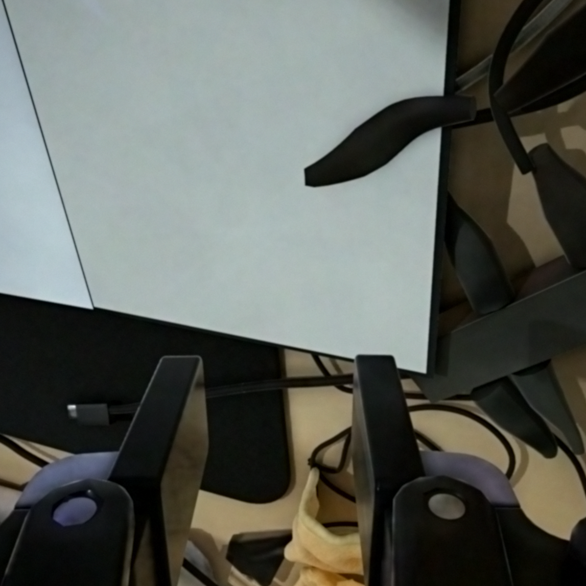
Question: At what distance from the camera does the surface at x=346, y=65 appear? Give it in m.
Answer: approx. 0.161m

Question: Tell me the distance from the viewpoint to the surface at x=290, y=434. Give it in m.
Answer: approx. 0.280m

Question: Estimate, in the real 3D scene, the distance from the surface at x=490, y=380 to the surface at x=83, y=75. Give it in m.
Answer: approx. 0.161m

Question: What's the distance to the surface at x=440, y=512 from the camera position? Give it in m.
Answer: approx. 0.069m

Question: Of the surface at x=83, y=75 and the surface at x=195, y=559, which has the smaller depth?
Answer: the surface at x=83, y=75

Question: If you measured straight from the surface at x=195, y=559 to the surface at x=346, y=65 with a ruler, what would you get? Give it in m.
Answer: approx. 0.304m

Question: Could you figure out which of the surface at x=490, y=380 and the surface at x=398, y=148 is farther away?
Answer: the surface at x=490, y=380

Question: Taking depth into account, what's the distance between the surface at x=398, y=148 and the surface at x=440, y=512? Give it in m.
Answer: approx. 0.116m

